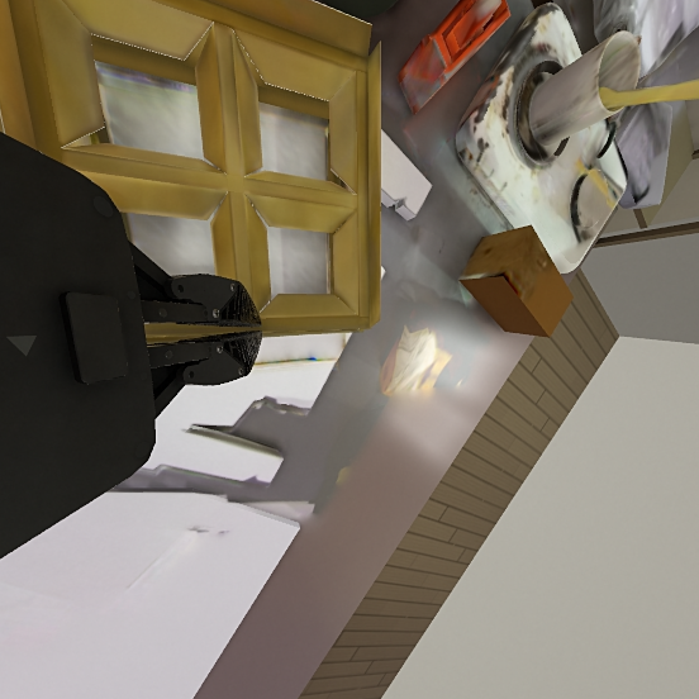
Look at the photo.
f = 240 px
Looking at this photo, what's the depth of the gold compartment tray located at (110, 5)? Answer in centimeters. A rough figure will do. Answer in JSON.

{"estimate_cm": 16}

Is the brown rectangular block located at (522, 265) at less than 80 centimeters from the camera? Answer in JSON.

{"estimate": true}

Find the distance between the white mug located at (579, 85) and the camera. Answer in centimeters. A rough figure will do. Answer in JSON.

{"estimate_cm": 34}

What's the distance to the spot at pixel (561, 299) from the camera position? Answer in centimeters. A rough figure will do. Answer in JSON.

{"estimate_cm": 43}

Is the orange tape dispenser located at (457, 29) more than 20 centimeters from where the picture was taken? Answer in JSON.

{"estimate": true}

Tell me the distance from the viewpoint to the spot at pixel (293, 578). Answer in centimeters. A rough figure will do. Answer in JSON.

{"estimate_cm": 42}

